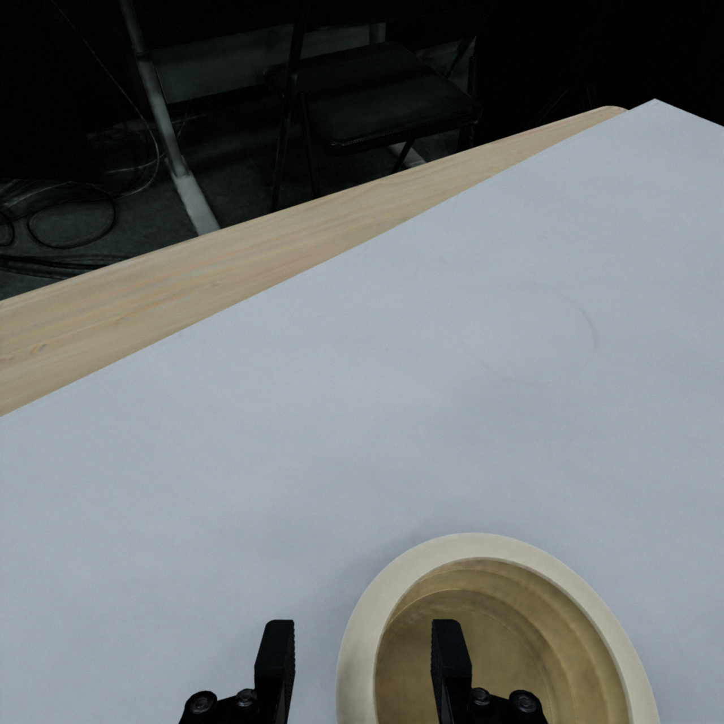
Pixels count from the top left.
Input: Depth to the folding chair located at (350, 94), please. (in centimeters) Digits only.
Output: 111.3
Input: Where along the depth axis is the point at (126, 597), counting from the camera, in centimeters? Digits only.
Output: 26.2
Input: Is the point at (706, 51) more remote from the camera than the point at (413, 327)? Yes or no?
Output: Yes.
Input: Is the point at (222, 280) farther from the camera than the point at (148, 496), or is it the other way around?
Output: point at (222, 280)
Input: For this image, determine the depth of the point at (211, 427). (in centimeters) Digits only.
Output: 32.5
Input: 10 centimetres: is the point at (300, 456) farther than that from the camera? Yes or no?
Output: Yes.
